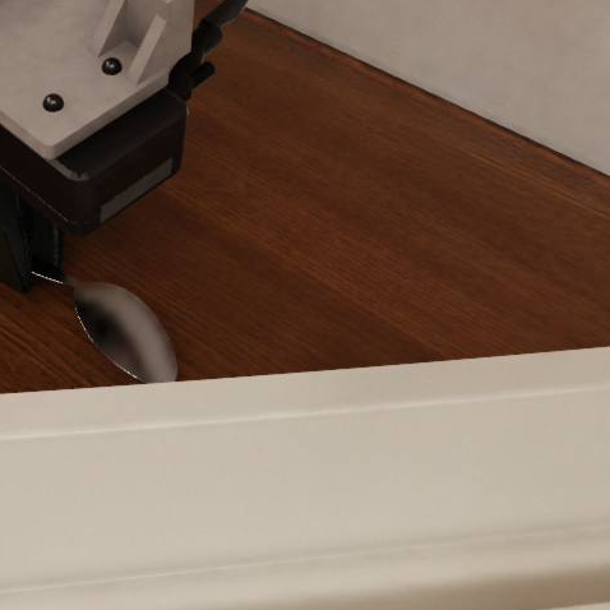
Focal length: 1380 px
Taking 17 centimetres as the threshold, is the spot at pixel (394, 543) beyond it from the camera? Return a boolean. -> true
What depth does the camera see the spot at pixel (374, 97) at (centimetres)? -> about 60.6 centimetres
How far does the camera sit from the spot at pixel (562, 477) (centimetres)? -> about 39.4 centimetres
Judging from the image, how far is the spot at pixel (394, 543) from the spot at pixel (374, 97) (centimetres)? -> about 26.8 centimetres
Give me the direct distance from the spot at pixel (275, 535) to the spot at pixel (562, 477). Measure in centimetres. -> about 8.4 centimetres
